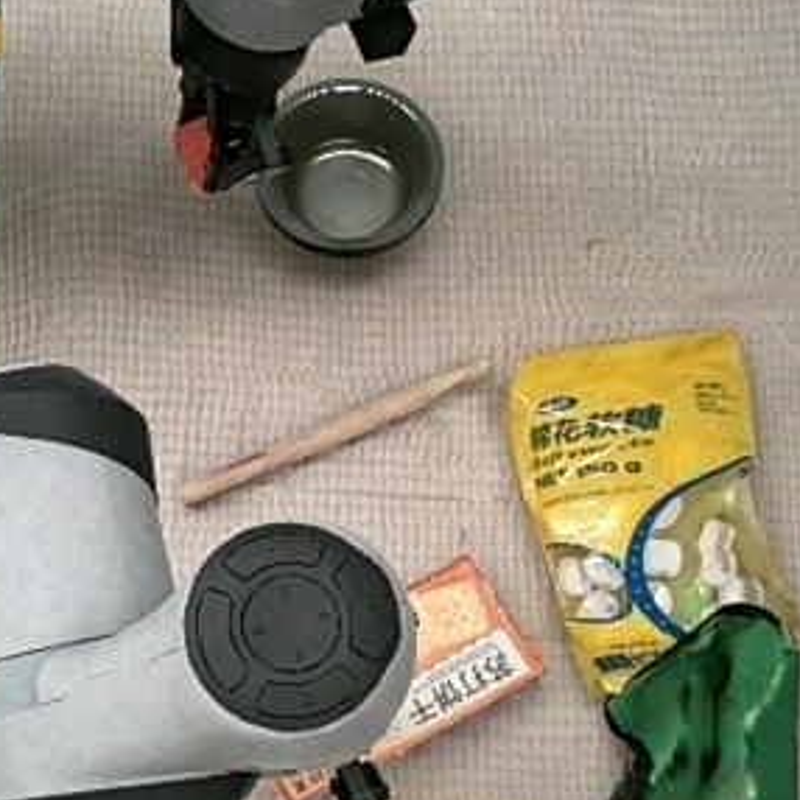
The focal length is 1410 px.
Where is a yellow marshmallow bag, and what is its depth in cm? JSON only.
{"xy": [667, 474], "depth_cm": 95.0}
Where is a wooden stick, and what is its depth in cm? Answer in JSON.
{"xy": [317, 437], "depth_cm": 98.7}
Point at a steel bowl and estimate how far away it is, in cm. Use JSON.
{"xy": [331, 135], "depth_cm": 102.1}
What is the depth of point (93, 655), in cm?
47.1
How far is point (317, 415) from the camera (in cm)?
100.5
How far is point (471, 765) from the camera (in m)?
0.969
